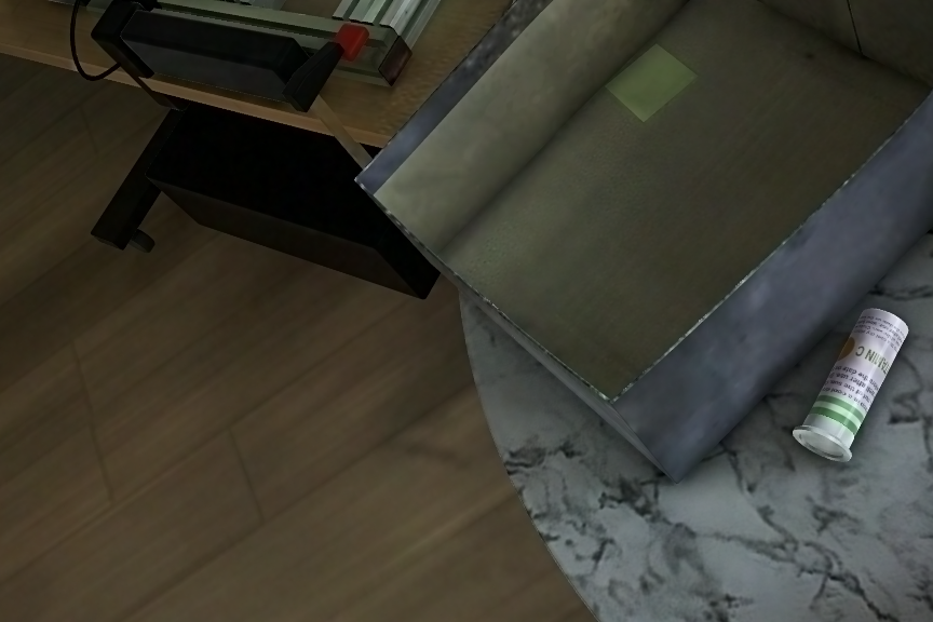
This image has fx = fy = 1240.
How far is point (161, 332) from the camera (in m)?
2.13
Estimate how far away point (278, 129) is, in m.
1.85
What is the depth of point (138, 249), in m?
2.25
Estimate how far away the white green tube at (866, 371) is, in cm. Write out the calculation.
Actual size ~ 2.7 cm
Endpoints: (838, 357), (883, 380)
Size in the image = sqrt((883 - 838)**2 + (380 - 357)**2) = 51 px
Depth = focal length * actual size / size in the image = 1240 * 2.7 / 51 = 65.6 cm
